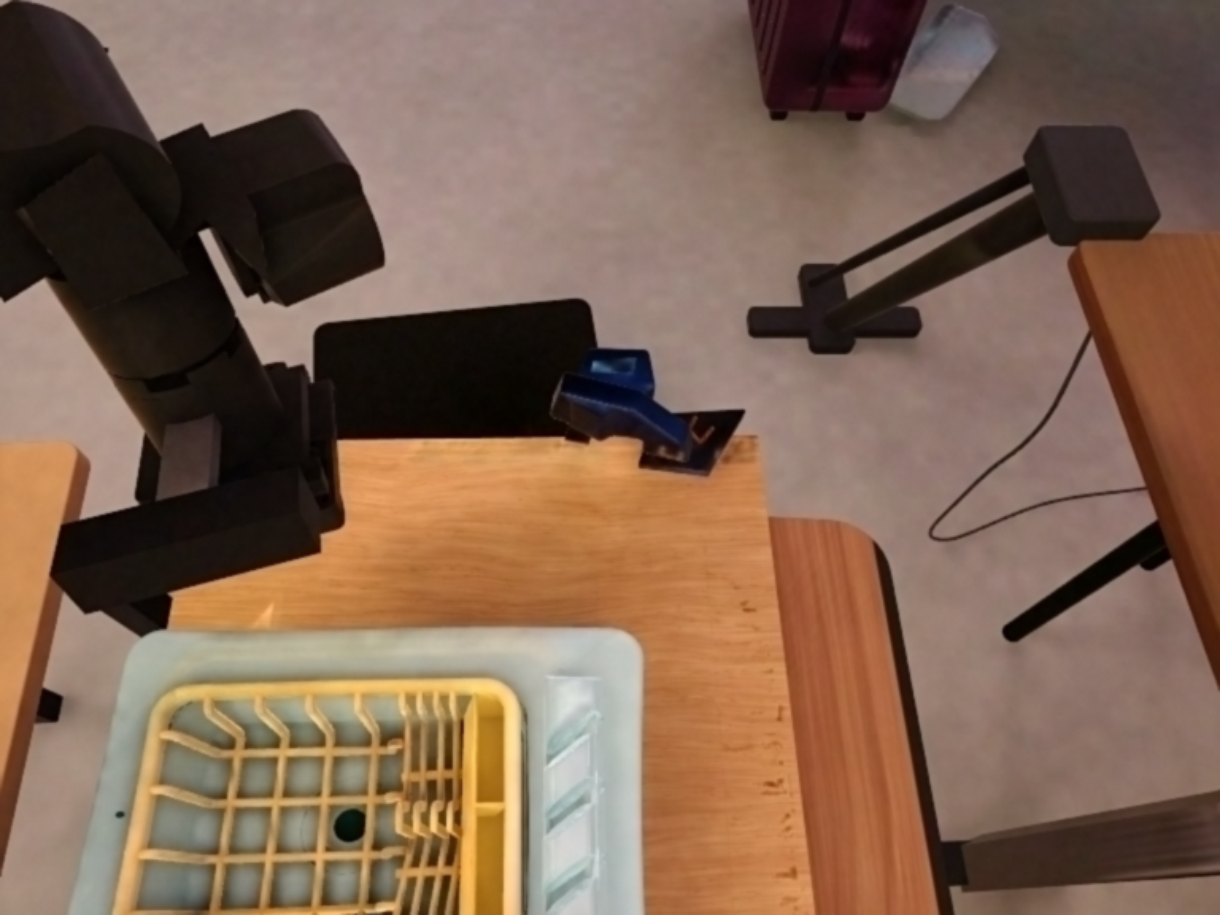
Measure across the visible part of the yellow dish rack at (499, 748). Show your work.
Actual size ≈ 18.4 cm
Edges: (135, 796), (520, 796)
Size in pixels = 520 - 135 = 385 px
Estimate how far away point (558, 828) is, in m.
0.422
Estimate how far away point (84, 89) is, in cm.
27.1
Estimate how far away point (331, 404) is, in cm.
45.6
